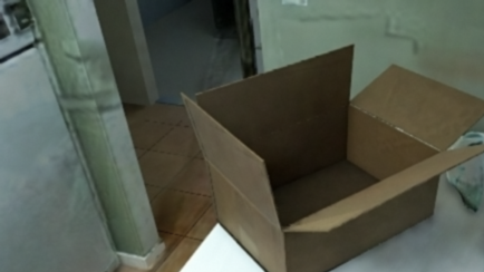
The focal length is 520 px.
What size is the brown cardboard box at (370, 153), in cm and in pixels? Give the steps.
Real size ≈ 58.4 cm
Opposite edges: (211, 199), (474, 124)
Size in the image = √((474 - 211)² + (199 - 124)²) = 273 px
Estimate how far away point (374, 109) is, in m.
1.241
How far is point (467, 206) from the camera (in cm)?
119.6
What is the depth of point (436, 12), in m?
1.304
